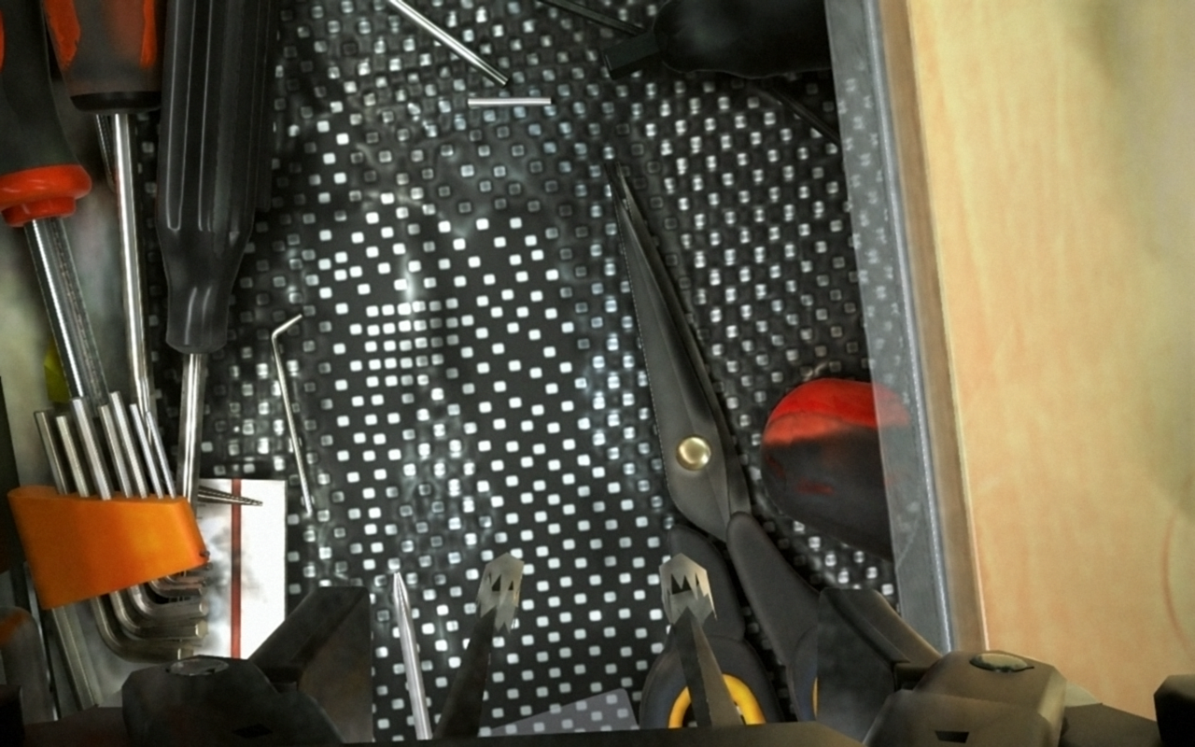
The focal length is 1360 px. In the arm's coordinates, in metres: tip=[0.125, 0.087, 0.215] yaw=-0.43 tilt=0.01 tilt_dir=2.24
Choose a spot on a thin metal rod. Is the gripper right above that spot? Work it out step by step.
Thin metal rod: at (296, 441)
Spot straight below the gripper: (602, 450)
Gap right in the image ≈ -0.076 m
Gap up in the image ≈ 0.001 m
Image right, in the arm's axes = (cos(yaw), sin(yaw)) = (cos(-0.43), sin(-0.43)) = (0.909, -0.417)
Image up, in the arm's axes = (-sin(yaw), cos(yaw)) = (0.417, 0.909)
Move = gap right · image right + gap up · image up = -0.076 · (0.909, -0.417) + 0.001 · (0.417, 0.909) = (-0.069, 0.033) m
Target = tip + move = (0.125, 0.087) + (-0.069, 0.033) = (0.056, 0.120) m
Length of the move = √((-0.069)² + 0.033²) = 0.076 m
Lined up (within 0.02 m)? 0.076 ≥ 0.02, so no
